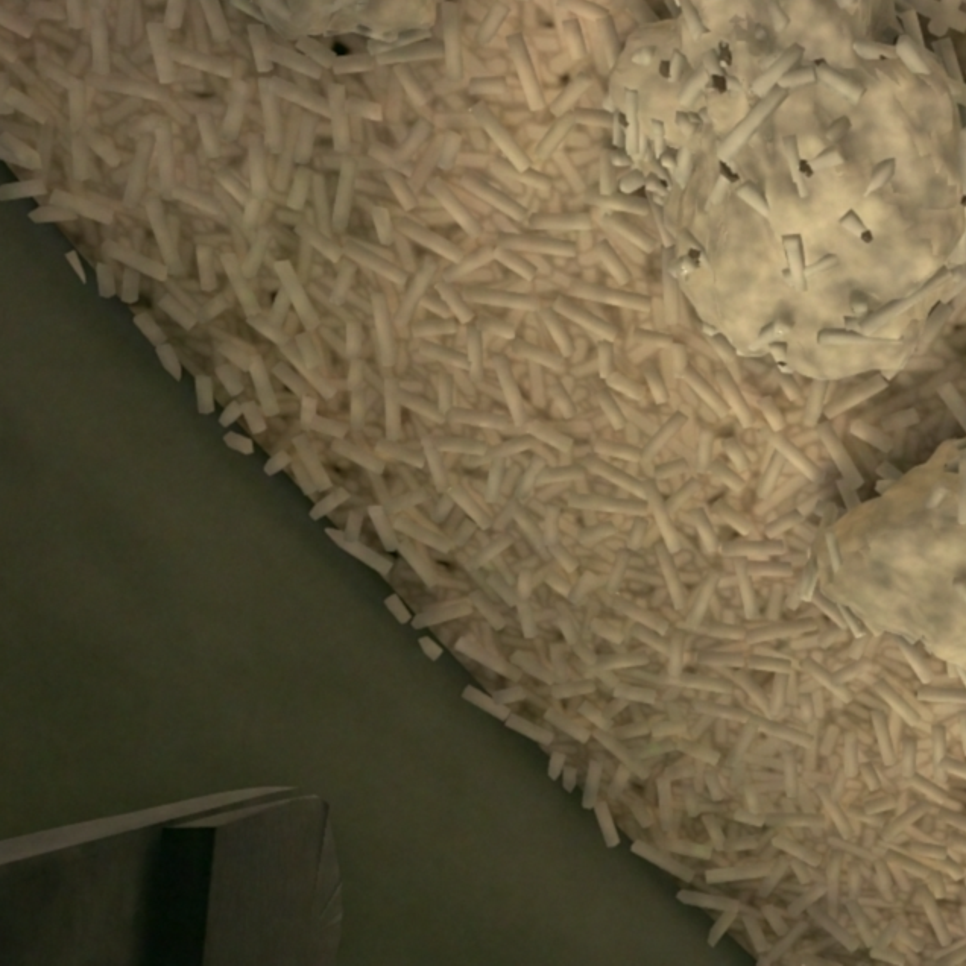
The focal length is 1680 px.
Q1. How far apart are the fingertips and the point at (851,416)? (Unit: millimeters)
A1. I'd put it at 53 millimeters.

